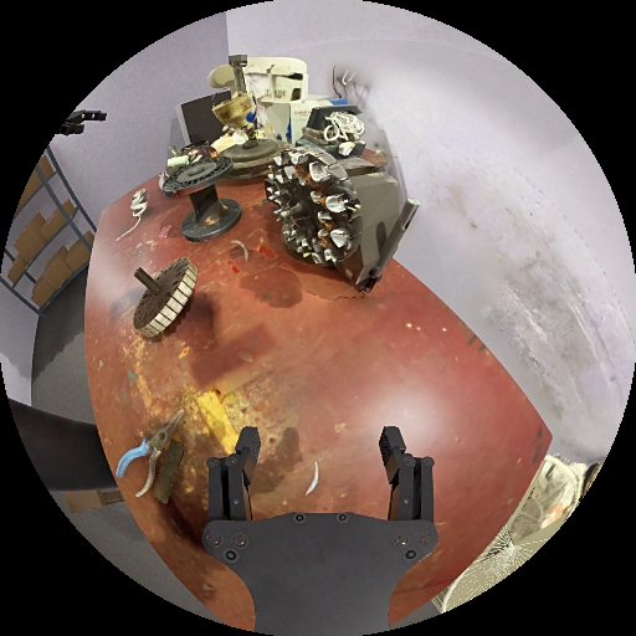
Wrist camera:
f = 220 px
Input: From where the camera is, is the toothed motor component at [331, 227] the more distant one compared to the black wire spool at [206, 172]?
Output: no
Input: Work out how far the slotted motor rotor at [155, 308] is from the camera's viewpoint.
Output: about 23.4 cm
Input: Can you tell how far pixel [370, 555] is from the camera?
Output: about 4.4 cm
